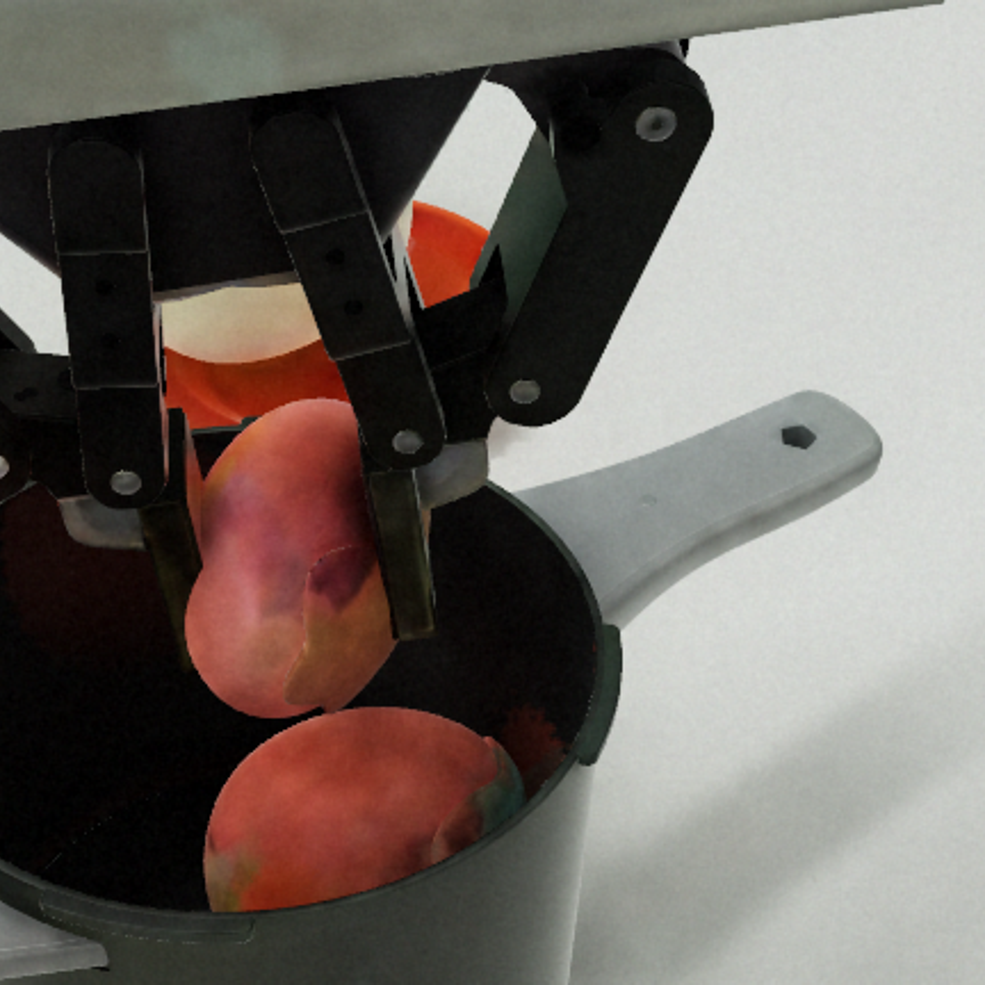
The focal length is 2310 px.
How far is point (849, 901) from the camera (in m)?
0.426
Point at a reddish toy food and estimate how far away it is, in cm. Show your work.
Location: (315, 589)
Opposite edges: (251, 424), (305, 710)
Apparent size = √((305 - 251)² + (710 - 424)²) = 291 px
Physical size ≈ 4.5 cm
Depth = focal length × physical size / apparent size = 2310 × 4.5 / 291 = 35.7 cm
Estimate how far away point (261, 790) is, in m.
0.393
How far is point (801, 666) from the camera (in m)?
0.469
